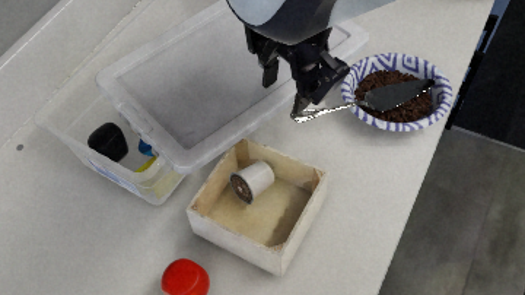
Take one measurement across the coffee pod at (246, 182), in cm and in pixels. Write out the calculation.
Real size ~ 5.9 cm
Opposite edges: (235, 194), (266, 163)
Size in pixels = sqrt((266 - 235)**2 + (194 - 163)**2) = 44 px
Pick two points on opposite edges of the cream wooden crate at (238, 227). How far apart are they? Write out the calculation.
Real size ~ 14.4 cm
Opposite edges: (230, 251), (282, 151)
Size in pixels = sqrt((282 - 230)**2 + (251 - 151)**2) = 113 px
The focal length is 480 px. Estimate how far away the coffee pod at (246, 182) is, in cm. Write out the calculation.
Distance = focal length * real size / size in pixels = 480 * 5.9 / 44 = 64.4 cm
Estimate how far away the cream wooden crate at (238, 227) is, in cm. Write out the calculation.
Distance = focal length * real size / size in pixels = 480 * 14.4 / 113 = 61.2 cm
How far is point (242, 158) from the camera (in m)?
0.67
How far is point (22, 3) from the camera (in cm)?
72.3
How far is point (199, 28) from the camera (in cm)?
68.1
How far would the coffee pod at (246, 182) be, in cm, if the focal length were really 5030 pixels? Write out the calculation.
Distance = focal length * real size / size in pixels = 5030 * 5.9 / 44 = 674.5 cm
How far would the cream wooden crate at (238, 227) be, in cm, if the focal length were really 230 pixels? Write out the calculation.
Distance = focal length * real size / size in pixels = 230 * 14.4 / 113 = 29.3 cm
